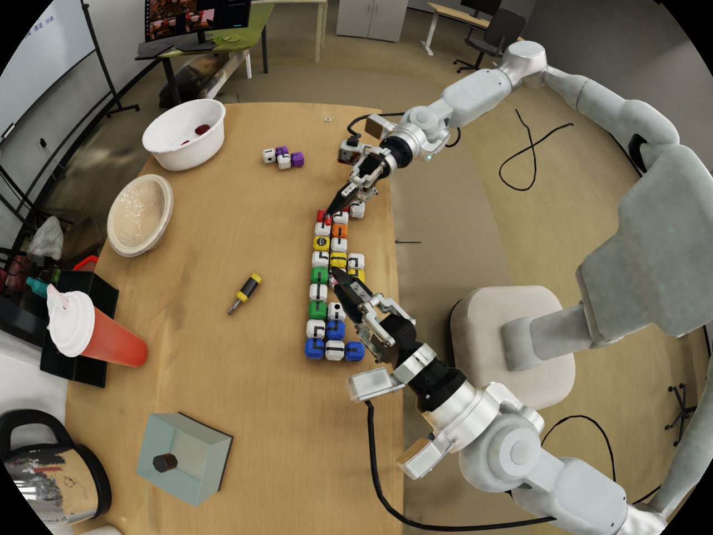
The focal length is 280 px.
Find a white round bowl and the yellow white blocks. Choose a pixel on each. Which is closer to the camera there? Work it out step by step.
White round bowl: at (165, 145), depth ≈ 61.0 cm
Yellow white blocks: at (355, 260), depth ≈ 49.1 cm
Depths: 49.1 < 61.0
Answer: yellow white blocks
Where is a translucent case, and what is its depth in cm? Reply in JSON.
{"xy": [189, 464], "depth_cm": 24.8}
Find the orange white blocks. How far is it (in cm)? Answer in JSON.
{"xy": [338, 239], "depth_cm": 50.7}
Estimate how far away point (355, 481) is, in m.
0.347
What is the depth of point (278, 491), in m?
0.323
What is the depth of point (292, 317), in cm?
46.0
